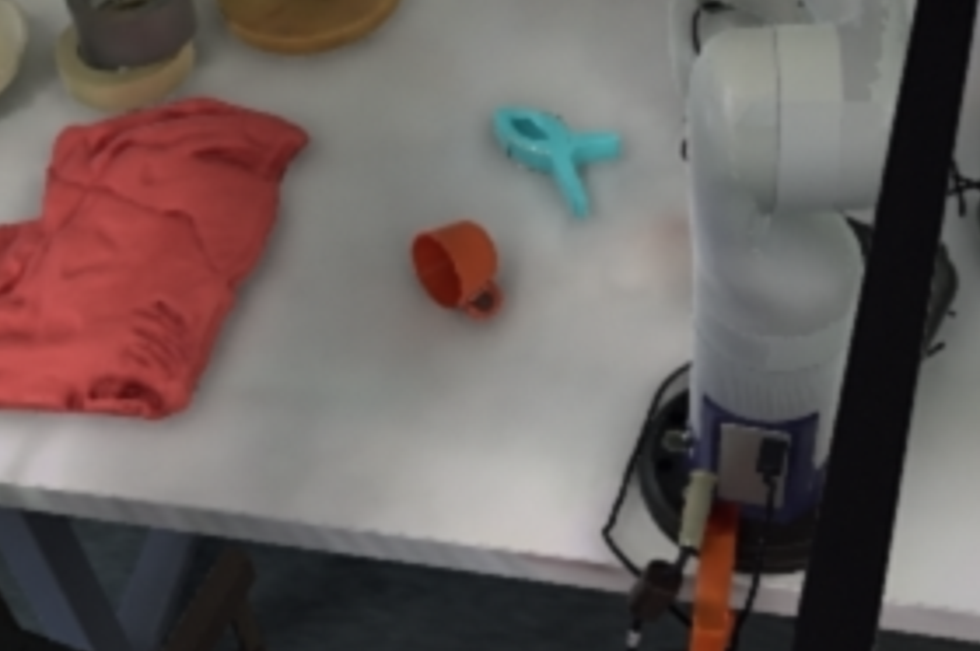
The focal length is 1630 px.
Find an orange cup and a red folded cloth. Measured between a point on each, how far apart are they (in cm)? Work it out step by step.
Orange cup: at (470, 271), depth ≈ 114.8 cm
Red folded cloth: at (127, 190), depth ≈ 125.0 cm
Gap in the image plane ≈ 26.8 cm
Depth gap = 125.0 − 114.8 = 10.2 cm
Straight-line distance = √(gap in the image plane² + depth gap²) = √(26.8² + 10.2²) = 28.7 cm
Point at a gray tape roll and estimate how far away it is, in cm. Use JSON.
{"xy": [176, 8], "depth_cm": 132.7}
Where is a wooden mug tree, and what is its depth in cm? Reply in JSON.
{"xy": [316, 1], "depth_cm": 138.8}
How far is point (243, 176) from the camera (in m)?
1.27
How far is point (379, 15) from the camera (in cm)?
137.8
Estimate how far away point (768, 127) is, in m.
0.78
